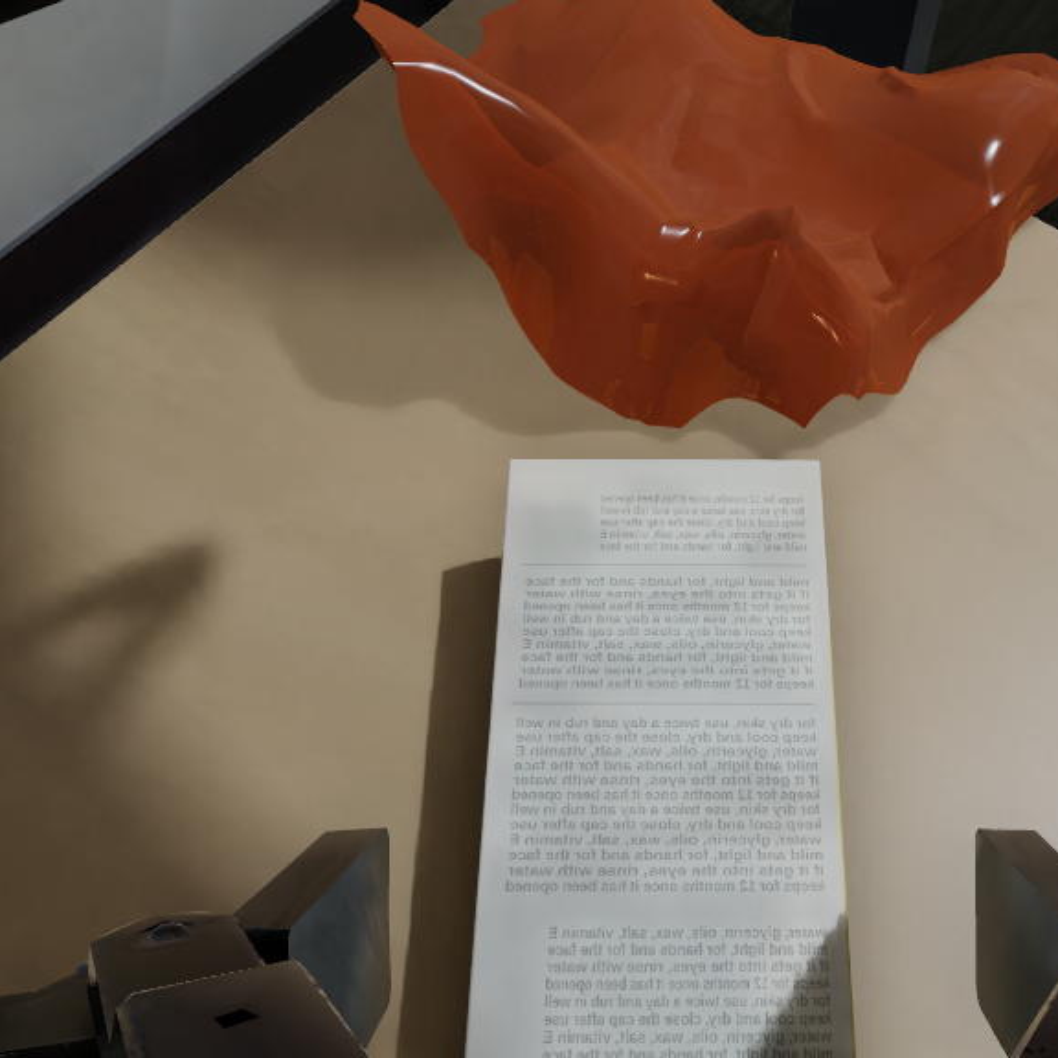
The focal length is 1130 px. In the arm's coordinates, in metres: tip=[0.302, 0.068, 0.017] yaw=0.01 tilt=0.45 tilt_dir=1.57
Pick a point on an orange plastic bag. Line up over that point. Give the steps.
Orange plastic bag: at (597, 129)
Going straight down, the gripper lands at: (679, 902)
Gap right in the picture ≈ -0.016 m
Gap up in the picture ≈ 0.151 m
Picture right, in the arm's axes = (cos(yaw), sin(yaw)) = (cos(0.01), sin(0.01)) = (1.000, 0.010)
Picture up, in the arm's axes = (-sin(yaw), cos(yaw)) = (-0.010, 1.000)
Move = gap right × picture right + gap up × picture up = -0.016 × (1.000, 0.010) + 0.151 × (-0.010, 1.000) = (-0.018, 0.151) m
Target = tip + move = (0.302, 0.068) + (-0.018, 0.151) = (0.284, 0.219) m
Distance to move = √((-0.018)² + 0.151²) = 0.152 m
Lined up to begin with (within 0.02 m)? 0.152 ≥ 0.02, so no
